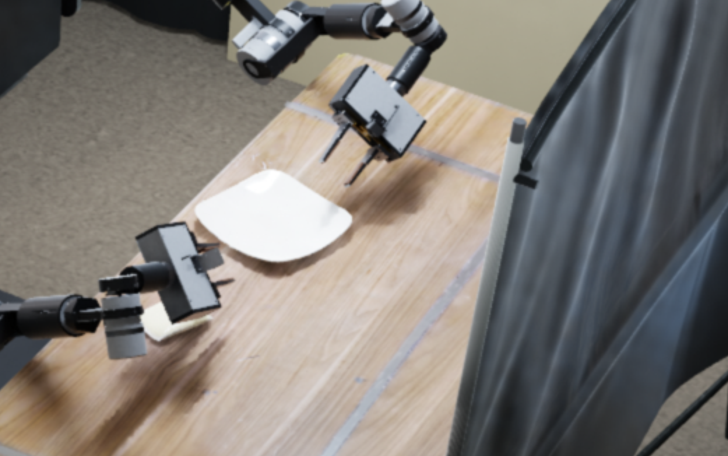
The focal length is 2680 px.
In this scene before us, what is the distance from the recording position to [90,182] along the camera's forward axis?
5938 mm

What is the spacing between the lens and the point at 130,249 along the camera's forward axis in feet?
18.86

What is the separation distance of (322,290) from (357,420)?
1.050 ft

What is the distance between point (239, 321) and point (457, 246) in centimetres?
42.1

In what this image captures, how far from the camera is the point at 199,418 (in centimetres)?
395.1

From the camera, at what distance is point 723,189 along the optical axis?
4.55 metres

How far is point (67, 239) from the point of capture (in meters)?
5.76

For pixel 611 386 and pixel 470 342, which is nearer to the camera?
pixel 470 342

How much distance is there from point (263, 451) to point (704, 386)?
1.85 m

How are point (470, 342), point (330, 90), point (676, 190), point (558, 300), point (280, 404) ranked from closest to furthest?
point (470, 342), point (558, 300), point (280, 404), point (676, 190), point (330, 90)

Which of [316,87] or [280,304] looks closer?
[280,304]

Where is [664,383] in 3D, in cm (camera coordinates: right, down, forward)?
(54.1, 28.1, 483.3)

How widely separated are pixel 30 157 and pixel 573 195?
269.4 centimetres

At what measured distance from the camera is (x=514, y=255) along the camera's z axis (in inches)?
126.50

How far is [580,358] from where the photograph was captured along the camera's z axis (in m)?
4.02

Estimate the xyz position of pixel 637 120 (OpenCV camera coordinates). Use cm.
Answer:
(39.4, -15.4, 386.4)

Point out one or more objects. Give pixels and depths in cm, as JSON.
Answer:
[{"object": "white plate", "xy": [236, 216], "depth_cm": 436.3}]

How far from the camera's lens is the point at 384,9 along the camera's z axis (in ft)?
14.49
